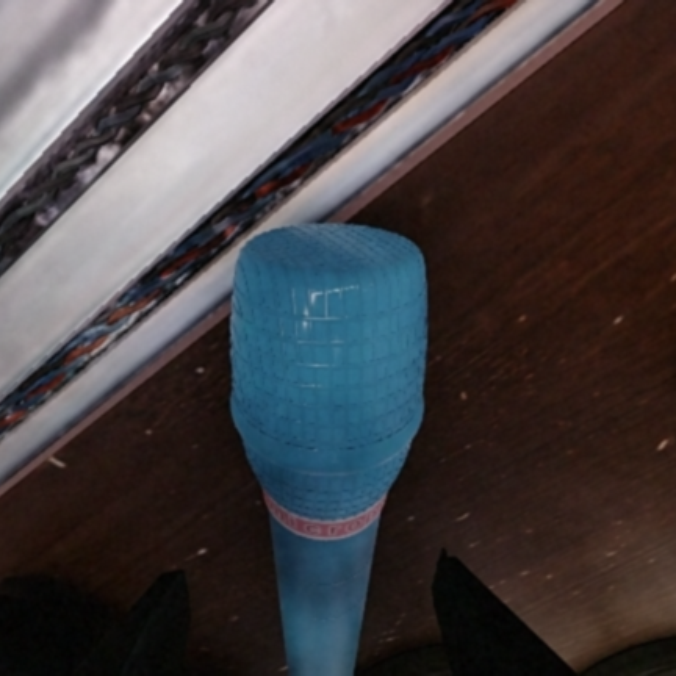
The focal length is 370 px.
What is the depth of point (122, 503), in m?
0.134
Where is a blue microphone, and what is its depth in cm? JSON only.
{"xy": [338, 456], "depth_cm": 6.9}
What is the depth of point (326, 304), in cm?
5.7
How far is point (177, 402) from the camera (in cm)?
11.6
